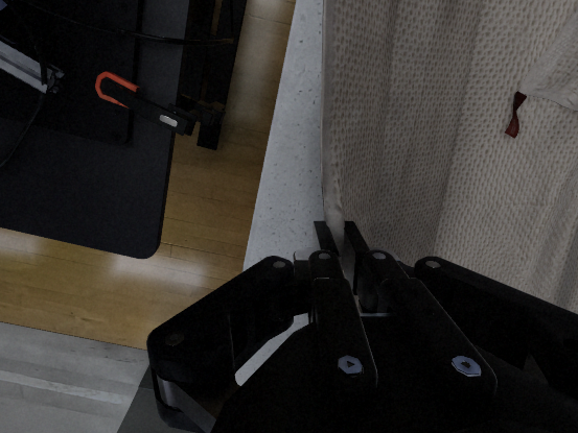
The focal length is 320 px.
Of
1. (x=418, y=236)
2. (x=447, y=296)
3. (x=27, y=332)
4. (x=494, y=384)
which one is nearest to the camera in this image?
(x=494, y=384)

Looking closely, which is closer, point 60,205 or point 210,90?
point 60,205

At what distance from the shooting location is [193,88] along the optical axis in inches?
39.64

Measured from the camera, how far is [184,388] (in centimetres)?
8.0

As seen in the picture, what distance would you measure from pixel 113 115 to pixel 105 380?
1.712 metres

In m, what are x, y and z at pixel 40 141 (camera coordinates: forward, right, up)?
(0.350, -0.290, 0.088)

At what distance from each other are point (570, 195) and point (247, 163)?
0.962 m

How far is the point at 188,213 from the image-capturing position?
1.224 m

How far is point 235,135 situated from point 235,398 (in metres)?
1.103

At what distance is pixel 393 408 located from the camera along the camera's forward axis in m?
0.070

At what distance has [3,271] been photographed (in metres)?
1.324

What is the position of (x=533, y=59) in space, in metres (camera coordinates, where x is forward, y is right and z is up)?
(0.251, 0.188, 0.122)

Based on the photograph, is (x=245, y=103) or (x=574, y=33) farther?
(x=245, y=103)

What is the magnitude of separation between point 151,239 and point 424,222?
1.056ft

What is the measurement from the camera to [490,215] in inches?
11.90

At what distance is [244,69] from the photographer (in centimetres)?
102.5

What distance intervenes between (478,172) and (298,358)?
27.2 centimetres

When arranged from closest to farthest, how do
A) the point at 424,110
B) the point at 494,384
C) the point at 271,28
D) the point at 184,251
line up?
the point at 494,384 < the point at 424,110 < the point at 271,28 < the point at 184,251

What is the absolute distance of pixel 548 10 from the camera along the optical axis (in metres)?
0.238

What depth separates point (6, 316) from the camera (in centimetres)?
141.8

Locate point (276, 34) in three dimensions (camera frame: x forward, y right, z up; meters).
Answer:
(0.987, -0.042, 0.582)

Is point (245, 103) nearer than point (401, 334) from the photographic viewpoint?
No

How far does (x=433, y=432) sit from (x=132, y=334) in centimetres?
166.4
